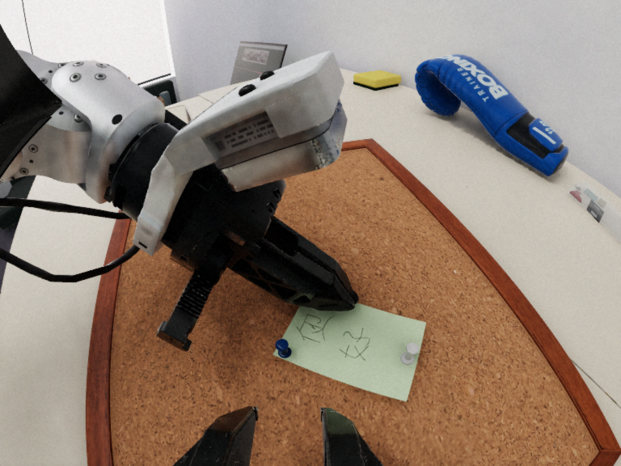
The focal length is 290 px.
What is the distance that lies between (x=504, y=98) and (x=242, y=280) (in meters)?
0.450

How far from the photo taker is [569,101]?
31.5 cm

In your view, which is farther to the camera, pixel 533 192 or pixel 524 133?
pixel 524 133

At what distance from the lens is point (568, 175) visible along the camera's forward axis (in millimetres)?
323

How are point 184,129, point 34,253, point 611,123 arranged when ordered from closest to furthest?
point 184,129, point 34,253, point 611,123

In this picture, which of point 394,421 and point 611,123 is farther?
point 611,123

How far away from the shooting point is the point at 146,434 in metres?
0.109

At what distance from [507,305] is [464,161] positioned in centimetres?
23.1

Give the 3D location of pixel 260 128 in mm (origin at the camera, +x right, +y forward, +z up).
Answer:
(-14, 78, 30)

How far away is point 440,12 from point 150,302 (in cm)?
67.4

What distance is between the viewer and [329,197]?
253 millimetres

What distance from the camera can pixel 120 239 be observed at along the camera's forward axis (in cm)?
21.5

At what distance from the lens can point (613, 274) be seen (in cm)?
18.3

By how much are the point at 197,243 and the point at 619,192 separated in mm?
615

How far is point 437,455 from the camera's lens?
0.337ft

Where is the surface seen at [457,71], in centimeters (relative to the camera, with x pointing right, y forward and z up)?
(22.7, 35.7, 24.9)

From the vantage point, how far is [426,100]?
0.430 meters
